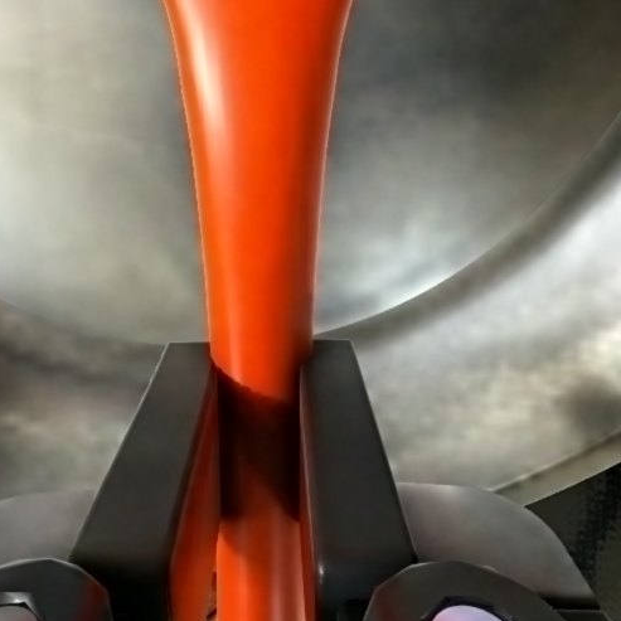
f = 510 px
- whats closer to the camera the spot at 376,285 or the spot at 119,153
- the spot at 119,153
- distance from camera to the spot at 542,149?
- 13.4 cm
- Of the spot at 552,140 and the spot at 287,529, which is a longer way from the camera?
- the spot at 552,140
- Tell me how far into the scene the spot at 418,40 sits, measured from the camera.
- 11.9 cm
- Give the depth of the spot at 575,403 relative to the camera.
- 13.5 cm
